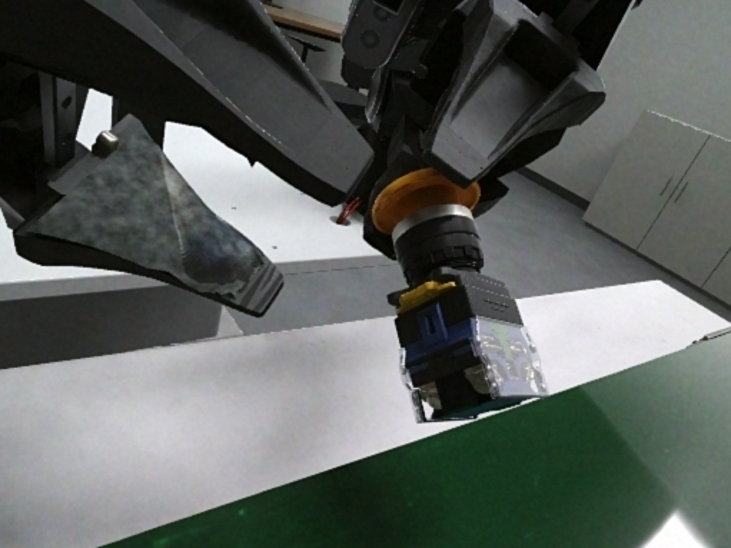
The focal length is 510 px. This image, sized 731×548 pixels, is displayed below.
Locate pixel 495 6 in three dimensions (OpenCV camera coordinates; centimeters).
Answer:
(4.2, -8.7, 17.0)

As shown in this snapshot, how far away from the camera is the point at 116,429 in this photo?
0.827 ft

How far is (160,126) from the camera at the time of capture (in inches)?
16.08

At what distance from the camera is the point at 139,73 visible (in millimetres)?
96

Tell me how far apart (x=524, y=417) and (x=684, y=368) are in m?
0.17

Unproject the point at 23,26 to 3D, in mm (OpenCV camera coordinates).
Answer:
(-58, -42, 87)

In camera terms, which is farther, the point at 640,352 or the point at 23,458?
the point at 640,352

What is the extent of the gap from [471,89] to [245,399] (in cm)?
21.4

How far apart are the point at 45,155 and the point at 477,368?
0.461 ft

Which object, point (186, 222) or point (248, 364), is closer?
point (186, 222)

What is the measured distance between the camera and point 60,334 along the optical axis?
65.7 cm

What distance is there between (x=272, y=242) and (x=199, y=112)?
0.39 meters

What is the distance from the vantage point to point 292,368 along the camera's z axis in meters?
0.33

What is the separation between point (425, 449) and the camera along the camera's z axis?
0.677 ft

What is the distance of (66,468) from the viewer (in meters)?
0.23

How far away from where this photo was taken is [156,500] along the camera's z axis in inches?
8.91

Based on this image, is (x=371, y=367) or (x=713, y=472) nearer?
(x=713, y=472)
